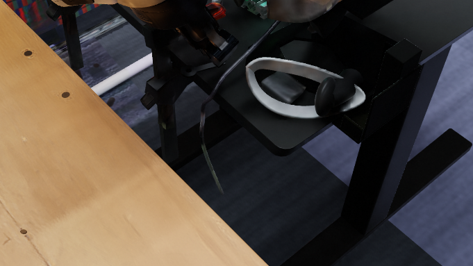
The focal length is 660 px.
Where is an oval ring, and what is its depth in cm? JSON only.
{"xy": [349, 93], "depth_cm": 67.5}
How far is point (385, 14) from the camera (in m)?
0.80
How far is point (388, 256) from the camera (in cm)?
152.5
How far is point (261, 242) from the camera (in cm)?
154.9
